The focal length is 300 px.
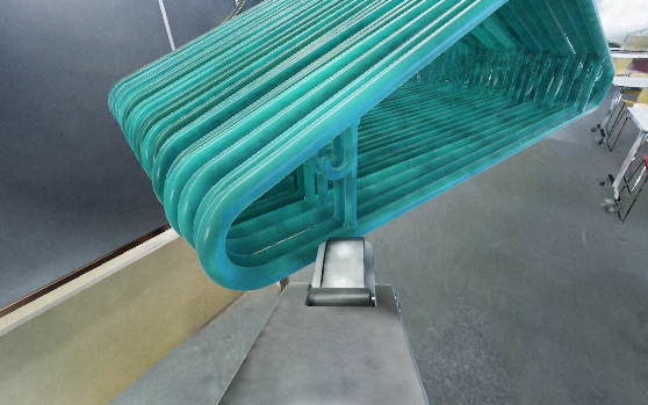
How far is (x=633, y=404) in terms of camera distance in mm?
1241

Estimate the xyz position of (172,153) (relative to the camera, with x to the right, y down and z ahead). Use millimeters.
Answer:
(-63, -20, 131)

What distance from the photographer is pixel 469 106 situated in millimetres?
308

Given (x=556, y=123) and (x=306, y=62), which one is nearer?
(x=306, y=62)

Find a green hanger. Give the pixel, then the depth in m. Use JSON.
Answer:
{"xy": [217, 209], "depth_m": 0.092}

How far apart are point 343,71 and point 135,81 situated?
0.204 meters

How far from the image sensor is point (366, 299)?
6.5cm

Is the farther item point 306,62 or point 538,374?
point 538,374

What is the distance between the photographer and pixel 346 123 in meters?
0.106

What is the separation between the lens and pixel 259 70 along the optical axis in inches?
6.58

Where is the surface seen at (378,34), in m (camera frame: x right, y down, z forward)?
(0.025, -0.076, 0.136)

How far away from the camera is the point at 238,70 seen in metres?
0.176

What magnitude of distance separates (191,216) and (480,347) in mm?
1804

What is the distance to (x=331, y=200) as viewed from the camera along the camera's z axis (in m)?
0.159

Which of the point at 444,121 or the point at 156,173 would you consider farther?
the point at 444,121

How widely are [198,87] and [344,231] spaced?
121mm

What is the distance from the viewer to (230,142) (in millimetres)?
115

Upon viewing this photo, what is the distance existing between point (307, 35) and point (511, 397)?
5.626ft
